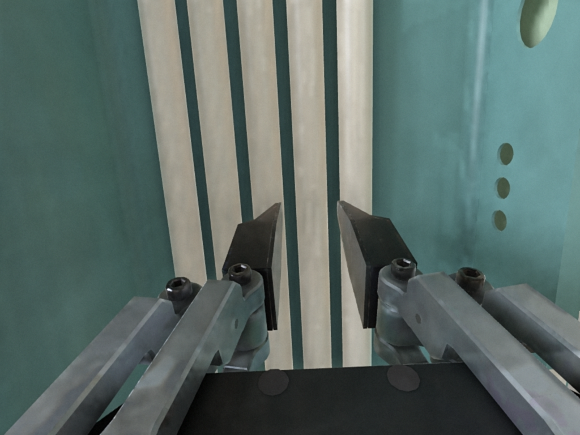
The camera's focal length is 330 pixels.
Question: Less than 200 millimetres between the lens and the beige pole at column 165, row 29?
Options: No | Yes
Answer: Yes

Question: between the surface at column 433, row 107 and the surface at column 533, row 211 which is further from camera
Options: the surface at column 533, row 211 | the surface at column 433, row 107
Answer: the surface at column 433, row 107

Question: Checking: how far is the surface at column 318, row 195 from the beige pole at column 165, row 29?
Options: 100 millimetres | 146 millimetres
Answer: 100 millimetres

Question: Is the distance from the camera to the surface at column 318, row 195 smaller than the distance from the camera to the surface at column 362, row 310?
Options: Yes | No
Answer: No

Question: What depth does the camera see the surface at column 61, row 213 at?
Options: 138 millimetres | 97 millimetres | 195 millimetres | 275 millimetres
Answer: 138 millimetres

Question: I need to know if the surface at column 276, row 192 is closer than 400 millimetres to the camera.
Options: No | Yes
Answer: Yes

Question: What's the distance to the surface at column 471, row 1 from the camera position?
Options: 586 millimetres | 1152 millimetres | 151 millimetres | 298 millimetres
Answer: 151 millimetres

